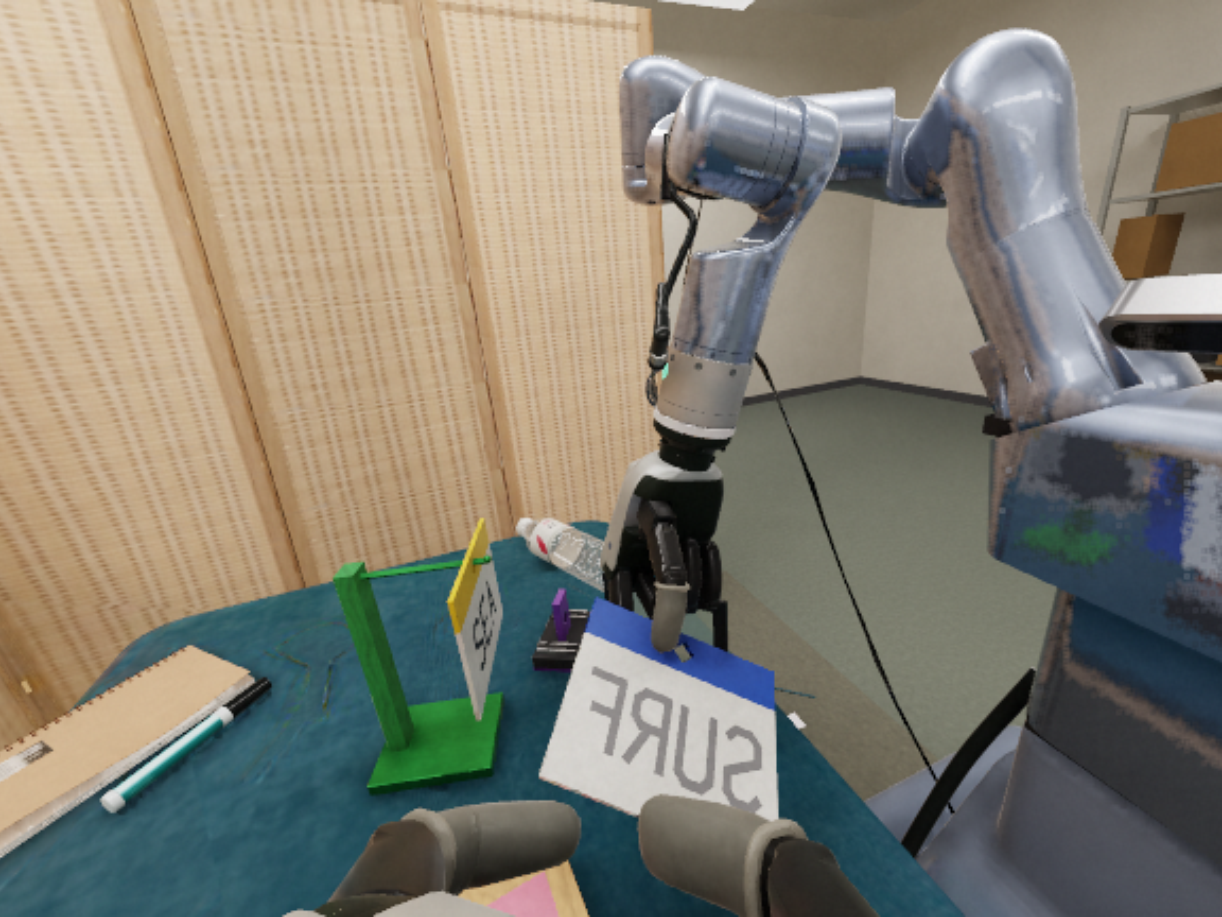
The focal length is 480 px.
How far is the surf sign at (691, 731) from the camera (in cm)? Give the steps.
True size: about 13.2 cm
Opposite edges: (566, 690), (776, 760)
Size in pixels = sqrt((776 - 566)^2 + (760 - 690)^2) = 221 px
Distance from the camera = focal length * true size / size in pixels = 480 * 13.2 / 221 = 28.7 cm
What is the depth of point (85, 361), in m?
0.859
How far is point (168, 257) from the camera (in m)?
0.869
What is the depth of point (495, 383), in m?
1.161
